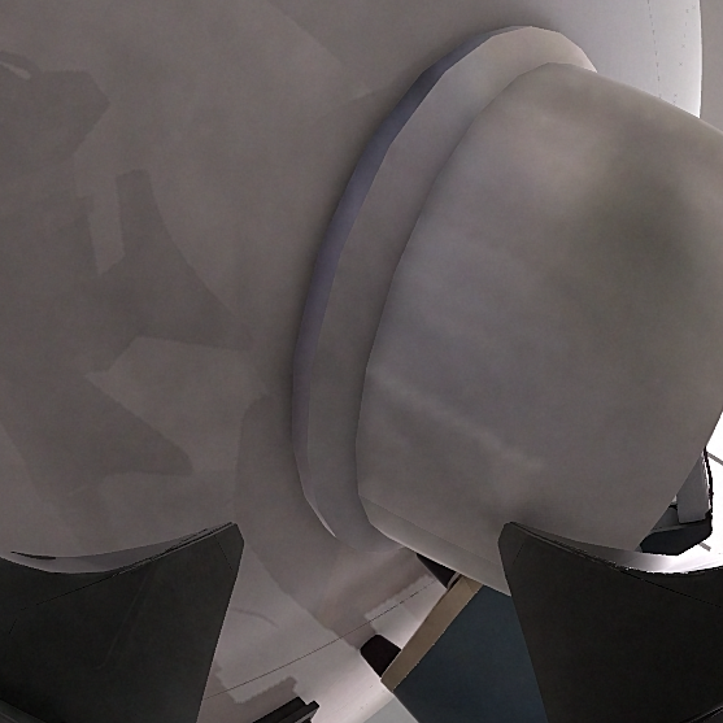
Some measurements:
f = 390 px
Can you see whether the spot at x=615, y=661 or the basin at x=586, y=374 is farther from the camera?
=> The basin at x=586, y=374 is further away.
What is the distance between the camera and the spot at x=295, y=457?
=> Looks like 6 inches.
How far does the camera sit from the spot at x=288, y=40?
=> The spot at x=288, y=40 sits about 3 inches away.
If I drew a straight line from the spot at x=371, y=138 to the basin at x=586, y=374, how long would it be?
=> approx 4 inches
